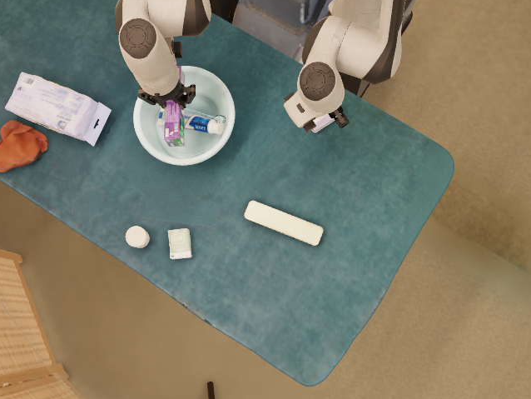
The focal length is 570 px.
width of the light purple tissue pack seen at x=66, y=103 (cm): 12
lens-to-light purple tissue pack seen at x=66, y=103 distance (cm): 147
the light purple tissue pack seen at x=66, y=103 → the orange-brown cloth seen at x=14, y=153 length (cm): 20
the light purple tissue pack seen at x=66, y=103 actual length (cm): 25
